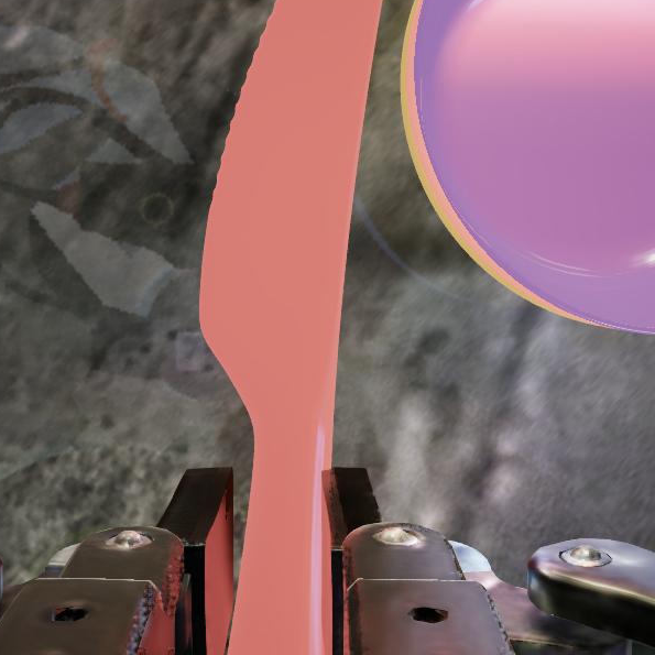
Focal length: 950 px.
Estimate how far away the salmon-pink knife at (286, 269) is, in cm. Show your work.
Actual size ≈ 2.2 cm
Endpoints: (202, 262), (344, 275)
Apparent size = sqrt((344 - 202)^2 + (275 - 262)^2) = 143 px
Depth = focal length * actual size / apparent size = 950 * 2.2 / 143 = 14.6 cm
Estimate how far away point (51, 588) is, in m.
0.077
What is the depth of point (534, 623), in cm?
9.5
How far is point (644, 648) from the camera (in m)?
0.097
